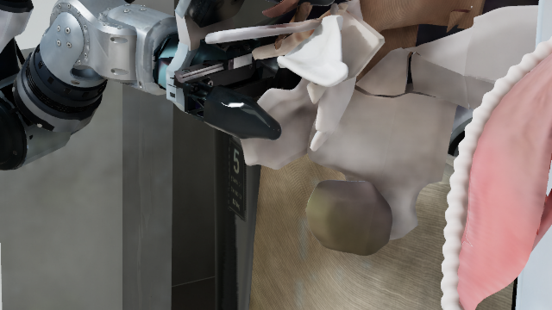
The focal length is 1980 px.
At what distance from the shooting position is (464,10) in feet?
4.429

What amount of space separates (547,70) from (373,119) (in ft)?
1.282

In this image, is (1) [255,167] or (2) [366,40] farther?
(1) [255,167]

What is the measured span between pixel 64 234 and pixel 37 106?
35.9cm

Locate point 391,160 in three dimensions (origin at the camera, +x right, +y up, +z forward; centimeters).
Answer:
(8.1, -0.4, 140.3)

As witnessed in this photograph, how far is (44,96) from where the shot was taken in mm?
1553

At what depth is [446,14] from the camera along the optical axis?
4.464 ft

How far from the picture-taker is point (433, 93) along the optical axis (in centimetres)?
135.8

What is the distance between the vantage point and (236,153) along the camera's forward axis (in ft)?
6.072

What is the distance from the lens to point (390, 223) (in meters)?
1.407

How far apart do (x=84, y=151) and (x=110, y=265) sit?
128 mm

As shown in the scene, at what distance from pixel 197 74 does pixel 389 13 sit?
0.154 m

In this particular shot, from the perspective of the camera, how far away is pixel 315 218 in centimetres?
140.0

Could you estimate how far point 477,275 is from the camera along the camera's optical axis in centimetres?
99.1

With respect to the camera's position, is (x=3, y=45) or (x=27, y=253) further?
(x=27, y=253)

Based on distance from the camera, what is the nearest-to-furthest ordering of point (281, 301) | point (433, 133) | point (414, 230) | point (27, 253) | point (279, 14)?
point (279, 14), point (433, 133), point (414, 230), point (281, 301), point (27, 253)

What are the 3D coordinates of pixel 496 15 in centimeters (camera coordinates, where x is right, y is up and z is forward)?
(14.3, 9.0, 128.3)

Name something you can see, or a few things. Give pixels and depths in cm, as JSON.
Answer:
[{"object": "crumpled cloth", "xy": [393, 139], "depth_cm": 139.3}]
